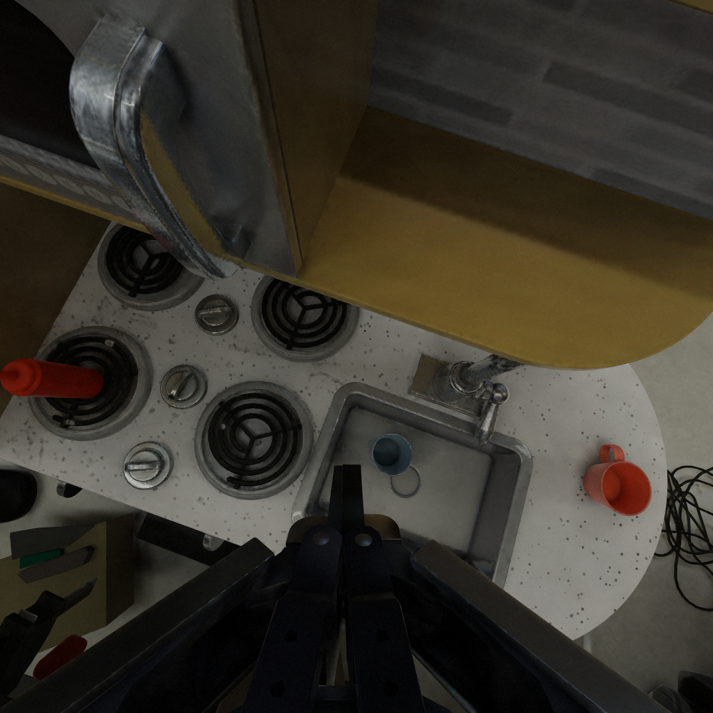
the faucet handle at pixel [496, 392] distance from lens = 16.2 in
the red bottle at pixel [44, 384] distance from lens = 13.6 in
the spot at [411, 127] distance from lens = 9.8 in
the spot at [680, 432] distance from lens = 41.1 in
the red cup at pixel [629, 495] distance from lens = 17.0 in
the spot at [269, 100] distance from lens = 4.4 in
far object the stove knob at pixel [218, 313] vs the spot at [326, 194] = the stove knob at pixel [218, 313]
